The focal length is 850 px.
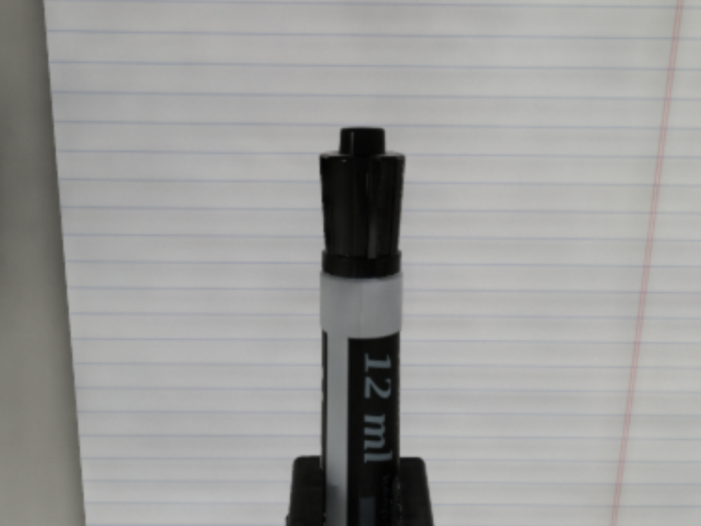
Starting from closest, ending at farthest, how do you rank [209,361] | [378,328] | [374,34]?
1. [378,328]
2. [374,34]
3. [209,361]

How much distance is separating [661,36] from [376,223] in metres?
0.133

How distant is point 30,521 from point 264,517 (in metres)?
0.083

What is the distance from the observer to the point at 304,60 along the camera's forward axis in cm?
24.7

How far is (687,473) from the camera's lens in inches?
11.46

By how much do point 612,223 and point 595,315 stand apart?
0.100 feet

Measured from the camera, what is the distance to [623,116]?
25.3 cm

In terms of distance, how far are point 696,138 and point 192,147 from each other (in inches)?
5.97

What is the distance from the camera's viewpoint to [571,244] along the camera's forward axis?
265 mm

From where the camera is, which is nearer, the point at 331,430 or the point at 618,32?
the point at 331,430

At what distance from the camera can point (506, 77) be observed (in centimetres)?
24.9

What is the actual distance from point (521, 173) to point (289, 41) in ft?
0.262

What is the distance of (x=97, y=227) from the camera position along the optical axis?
262 millimetres

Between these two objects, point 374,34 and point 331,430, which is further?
point 374,34

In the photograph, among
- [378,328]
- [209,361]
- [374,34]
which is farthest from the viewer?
[209,361]

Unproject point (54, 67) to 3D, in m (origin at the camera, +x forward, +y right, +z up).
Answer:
(0.247, -0.086, 0.057)

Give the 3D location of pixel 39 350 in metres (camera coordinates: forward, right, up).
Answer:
(0.282, -0.102, -0.029)

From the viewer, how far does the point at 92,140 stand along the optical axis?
0.254m

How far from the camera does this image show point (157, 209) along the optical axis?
26.1 cm

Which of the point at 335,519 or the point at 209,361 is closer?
the point at 335,519

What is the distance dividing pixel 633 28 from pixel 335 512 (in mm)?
162

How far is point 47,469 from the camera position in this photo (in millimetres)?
296

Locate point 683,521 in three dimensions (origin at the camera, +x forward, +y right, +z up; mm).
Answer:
(297, 116, -90)
